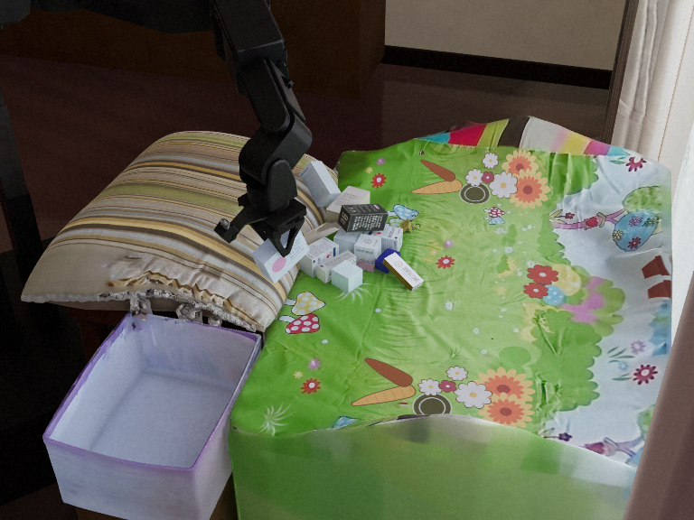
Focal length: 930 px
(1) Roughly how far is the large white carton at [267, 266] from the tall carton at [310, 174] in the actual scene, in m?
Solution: 0.36 m
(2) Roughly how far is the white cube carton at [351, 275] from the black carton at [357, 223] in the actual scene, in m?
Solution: 0.11 m
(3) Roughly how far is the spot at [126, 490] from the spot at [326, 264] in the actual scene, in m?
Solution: 0.54 m
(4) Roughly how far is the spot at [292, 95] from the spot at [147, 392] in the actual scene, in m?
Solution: 0.59 m
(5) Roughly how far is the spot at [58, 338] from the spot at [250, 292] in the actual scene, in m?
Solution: 0.71 m
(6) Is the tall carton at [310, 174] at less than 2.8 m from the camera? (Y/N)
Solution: Y
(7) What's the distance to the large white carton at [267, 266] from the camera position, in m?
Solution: About 1.51 m from the camera.
